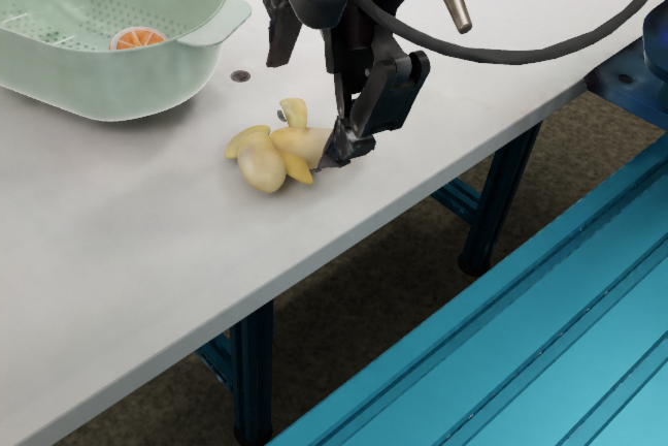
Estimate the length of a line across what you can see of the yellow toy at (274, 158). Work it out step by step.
Actual span ≈ 6.7 cm
Edge pixels: (247, 182), (310, 127)
Apparent span = √((310 − 247)² + (182 − 127)²) = 84 px
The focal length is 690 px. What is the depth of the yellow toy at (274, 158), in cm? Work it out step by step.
Depth = focal length × actual span / apparent span = 690 × 6.7 / 84 = 55.0 cm
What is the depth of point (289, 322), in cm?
134.3
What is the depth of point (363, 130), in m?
0.39
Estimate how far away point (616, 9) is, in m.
0.73
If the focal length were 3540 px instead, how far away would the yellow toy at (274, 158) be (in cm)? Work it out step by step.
Depth = focal length × actual span / apparent span = 3540 × 6.7 / 84 = 282.4 cm
